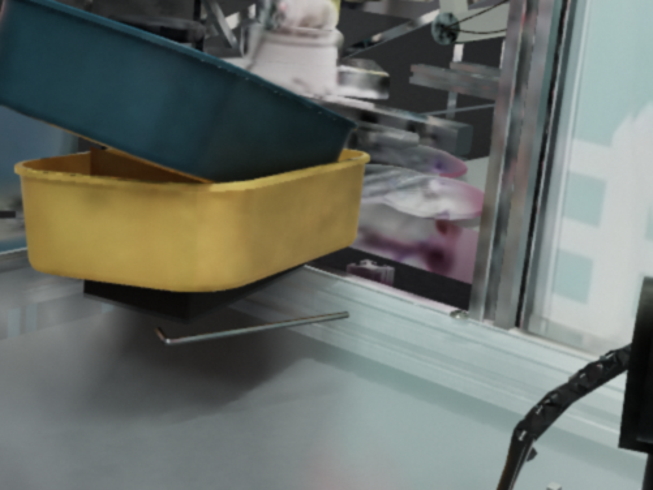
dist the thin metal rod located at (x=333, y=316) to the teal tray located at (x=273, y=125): 4.9 inches
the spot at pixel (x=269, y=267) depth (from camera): 29.1 inches
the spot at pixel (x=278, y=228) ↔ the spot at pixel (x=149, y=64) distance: 5.7 inches
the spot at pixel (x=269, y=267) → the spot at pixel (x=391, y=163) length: 17.1 inches
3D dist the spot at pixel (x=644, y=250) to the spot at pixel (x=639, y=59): 4.5 inches
